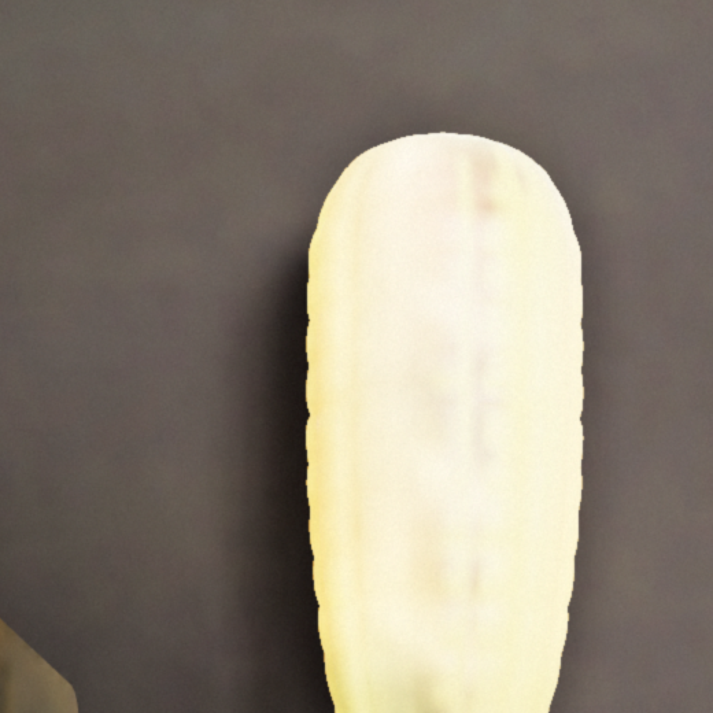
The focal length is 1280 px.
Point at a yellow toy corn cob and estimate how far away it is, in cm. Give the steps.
Location: (444, 283)
Edges: (307, 486), (581, 486)
Size in pixels = 581 - 307 = 274 px
Real size ~ 3.2 cm
Depth = focal length * real size / size in pixels = 1280 * 3.2 / 274 = 14.9 cm
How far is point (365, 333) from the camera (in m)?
0.144
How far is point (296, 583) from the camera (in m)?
0.173
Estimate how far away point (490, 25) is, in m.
0.182
